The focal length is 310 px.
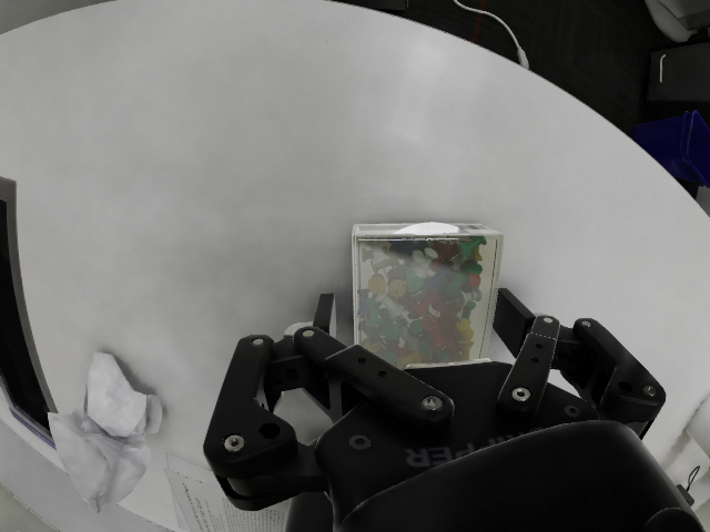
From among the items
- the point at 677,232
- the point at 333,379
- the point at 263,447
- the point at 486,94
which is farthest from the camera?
the point at 677,232

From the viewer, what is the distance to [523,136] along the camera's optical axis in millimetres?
136

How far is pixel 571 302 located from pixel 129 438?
1.041 feet

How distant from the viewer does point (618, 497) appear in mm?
23

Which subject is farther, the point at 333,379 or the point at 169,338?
the point at 169,338

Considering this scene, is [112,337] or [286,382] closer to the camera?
[286,382]

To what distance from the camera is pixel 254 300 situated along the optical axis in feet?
0.538

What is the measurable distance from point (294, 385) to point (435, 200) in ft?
0.347

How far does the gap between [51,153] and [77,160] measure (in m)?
0.033

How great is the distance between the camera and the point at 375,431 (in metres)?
0.072

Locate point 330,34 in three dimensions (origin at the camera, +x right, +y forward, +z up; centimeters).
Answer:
(-1.2, 12.1, 11.1)

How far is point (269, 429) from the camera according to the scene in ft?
0.237

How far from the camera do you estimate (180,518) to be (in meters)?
0.262

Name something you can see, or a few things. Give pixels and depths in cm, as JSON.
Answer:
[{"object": "crumpled white paper", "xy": [107, 429], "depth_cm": 14.1}]

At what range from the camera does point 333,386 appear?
9.7 cm

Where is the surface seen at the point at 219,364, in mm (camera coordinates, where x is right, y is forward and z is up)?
(-86, 178, -62)

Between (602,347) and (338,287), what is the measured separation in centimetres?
12.7

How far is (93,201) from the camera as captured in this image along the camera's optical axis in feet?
0.472
